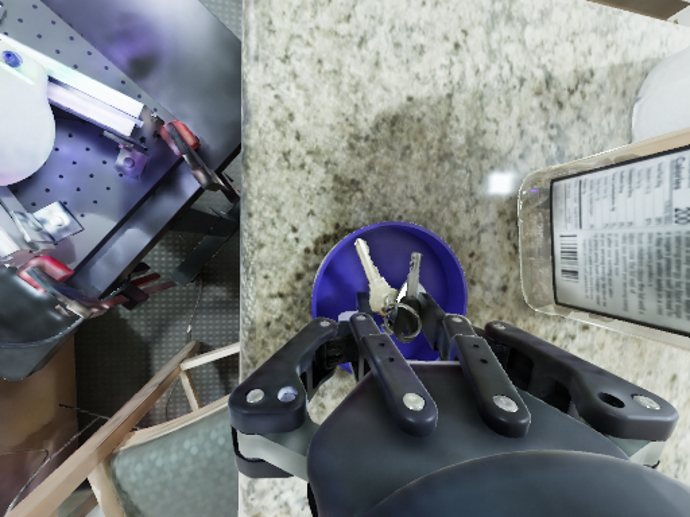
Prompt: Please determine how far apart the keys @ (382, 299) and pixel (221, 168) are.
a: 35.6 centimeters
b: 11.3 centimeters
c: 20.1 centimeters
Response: a

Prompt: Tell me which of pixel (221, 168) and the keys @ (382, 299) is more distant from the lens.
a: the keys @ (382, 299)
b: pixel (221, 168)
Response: b

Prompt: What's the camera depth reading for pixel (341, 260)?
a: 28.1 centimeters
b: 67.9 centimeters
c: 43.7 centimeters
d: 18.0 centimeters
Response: d

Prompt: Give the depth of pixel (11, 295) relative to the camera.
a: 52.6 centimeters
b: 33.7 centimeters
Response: b

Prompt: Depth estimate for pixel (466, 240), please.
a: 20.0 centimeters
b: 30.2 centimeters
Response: a

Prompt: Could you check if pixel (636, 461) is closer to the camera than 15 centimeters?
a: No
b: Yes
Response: b

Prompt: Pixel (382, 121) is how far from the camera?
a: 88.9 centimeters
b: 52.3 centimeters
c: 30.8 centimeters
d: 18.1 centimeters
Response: d

